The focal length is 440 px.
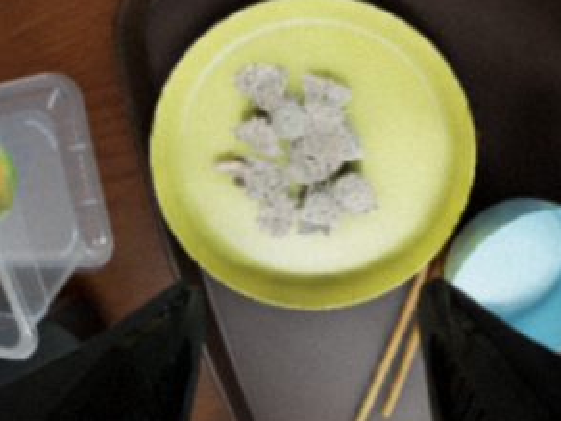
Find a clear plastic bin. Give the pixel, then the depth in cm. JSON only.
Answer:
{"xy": [39, 243], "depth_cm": 23.2}

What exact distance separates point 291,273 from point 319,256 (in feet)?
0.073

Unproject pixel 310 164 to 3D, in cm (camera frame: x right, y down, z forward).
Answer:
(1.6, -2.5, 24.0)

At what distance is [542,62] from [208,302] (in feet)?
0.891

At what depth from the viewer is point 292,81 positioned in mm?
240

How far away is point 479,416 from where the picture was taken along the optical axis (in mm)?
64

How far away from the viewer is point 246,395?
0.336 metres

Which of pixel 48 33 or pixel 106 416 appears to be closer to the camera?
pixel 106 416

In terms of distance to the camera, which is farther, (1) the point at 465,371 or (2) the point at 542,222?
(2) the point at 542,222

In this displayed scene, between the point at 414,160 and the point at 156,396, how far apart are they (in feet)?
0.696

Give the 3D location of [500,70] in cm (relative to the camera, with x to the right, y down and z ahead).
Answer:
(13.1, -8.2, 23.0)

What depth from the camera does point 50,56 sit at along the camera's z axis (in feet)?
0.823

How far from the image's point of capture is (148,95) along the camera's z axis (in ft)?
0.813

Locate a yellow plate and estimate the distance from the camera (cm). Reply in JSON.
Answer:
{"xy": [387, 241], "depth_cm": 27.3}

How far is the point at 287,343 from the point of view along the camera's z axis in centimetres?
31.2

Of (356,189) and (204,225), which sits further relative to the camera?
(204,225)

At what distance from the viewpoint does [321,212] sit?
252 millimetres

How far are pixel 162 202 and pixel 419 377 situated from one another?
9.20 inches

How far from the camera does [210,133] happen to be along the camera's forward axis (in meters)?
0.255
